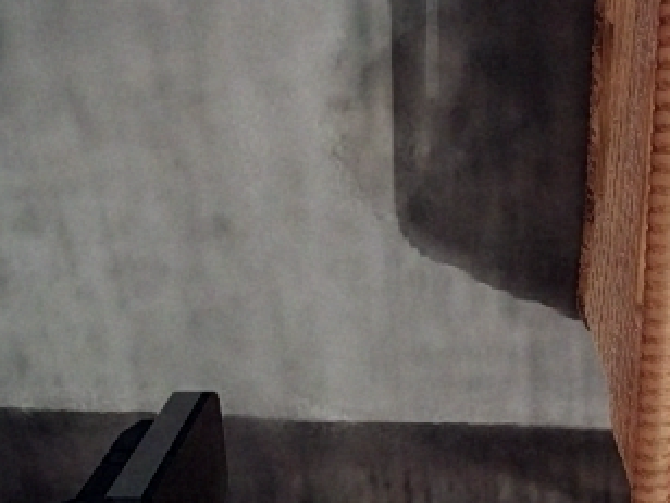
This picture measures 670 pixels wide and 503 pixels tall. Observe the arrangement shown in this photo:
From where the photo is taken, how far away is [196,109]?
1.971 ft

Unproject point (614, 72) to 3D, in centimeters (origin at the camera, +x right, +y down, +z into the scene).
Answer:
(14.4, -9.2, 50.5)

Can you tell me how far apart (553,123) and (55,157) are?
0.294 m

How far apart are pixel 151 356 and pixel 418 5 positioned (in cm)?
27.6

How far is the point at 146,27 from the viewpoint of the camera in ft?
1.938

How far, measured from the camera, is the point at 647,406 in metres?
0.351

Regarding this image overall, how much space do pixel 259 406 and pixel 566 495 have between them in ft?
0.696

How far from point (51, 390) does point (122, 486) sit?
0.552 metres

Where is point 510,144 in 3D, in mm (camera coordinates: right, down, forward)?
(103, -62, 579)

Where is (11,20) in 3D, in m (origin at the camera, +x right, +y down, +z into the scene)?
(-0.177, -0.127, 0.601)

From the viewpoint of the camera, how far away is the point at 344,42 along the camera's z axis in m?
0.576

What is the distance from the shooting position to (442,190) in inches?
23.37

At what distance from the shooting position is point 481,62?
0.568m

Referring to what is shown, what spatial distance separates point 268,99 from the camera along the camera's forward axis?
1.944 ft

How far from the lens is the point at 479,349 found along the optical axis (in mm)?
621

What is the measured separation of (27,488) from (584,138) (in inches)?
17.16

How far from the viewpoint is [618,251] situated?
44.6cm
